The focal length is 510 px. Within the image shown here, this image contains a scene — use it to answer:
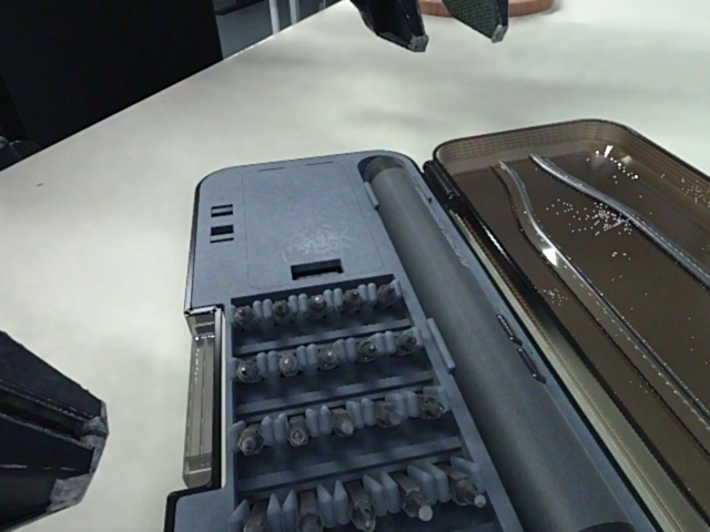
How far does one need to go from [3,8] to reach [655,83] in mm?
1241

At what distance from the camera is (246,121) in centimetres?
27.0

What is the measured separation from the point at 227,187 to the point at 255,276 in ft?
0.172

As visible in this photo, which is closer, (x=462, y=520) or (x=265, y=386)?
(x=462, y=520)

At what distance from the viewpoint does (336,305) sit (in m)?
0.124

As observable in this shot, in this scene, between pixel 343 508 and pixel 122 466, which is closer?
pixel 343 508

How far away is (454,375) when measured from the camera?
0.109 m

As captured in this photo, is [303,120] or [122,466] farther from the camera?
[303,120]

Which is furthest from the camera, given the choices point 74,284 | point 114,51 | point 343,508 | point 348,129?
point 114,51

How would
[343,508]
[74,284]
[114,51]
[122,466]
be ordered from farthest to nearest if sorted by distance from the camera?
[114,51] > [74,284] > [122,466] > [343,508]

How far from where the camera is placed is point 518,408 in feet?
0.305

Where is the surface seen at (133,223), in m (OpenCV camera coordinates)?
(-0.084, -0.016, 0.193)

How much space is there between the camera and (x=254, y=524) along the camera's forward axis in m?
0.079

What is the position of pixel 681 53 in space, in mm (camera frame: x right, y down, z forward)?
(218, -142, 341)

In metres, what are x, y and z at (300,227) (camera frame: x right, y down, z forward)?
(-0.017, -0.012, 0.155)

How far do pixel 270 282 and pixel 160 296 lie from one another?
0.045m

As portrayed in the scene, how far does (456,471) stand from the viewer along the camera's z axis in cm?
9.0

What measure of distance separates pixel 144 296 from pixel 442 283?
94mm

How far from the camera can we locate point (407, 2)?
158 millimetres

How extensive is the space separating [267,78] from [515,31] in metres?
0.205

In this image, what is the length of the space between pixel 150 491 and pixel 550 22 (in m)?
0.446

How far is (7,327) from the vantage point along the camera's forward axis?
0.150 metres

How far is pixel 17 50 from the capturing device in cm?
110.2
